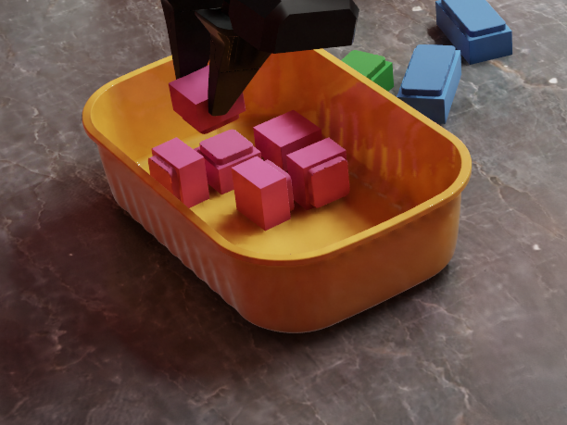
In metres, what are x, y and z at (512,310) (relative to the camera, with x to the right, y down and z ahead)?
(0.129, 0.055, 1.035)

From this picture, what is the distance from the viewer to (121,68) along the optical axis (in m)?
1.30

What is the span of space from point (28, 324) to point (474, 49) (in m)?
0.38

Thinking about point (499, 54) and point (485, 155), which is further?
point (499, 54)

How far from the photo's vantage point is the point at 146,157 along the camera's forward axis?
3.894 feet

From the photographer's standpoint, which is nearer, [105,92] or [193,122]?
[193,122]

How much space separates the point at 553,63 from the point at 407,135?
0.636 feet

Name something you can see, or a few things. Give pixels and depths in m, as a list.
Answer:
- pink toy brick (264, 196): 1.103 m
- blue long toy brick (468, 32): 1.255 m

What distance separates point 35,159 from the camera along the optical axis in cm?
121.2

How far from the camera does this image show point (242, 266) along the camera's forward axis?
39.50 inches

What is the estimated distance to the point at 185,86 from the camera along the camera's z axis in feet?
3.49

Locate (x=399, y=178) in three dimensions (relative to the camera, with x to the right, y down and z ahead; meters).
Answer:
(0.071, -0.021, 1.124)

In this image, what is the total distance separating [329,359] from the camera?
101.4 cm

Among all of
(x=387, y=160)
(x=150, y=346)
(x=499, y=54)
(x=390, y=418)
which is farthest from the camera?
(x=499, y=54)

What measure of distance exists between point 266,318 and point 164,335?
0.06m

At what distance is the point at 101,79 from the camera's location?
1.29 meters

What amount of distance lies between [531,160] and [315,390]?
25.0 centimetres

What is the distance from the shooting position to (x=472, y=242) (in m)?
1.09
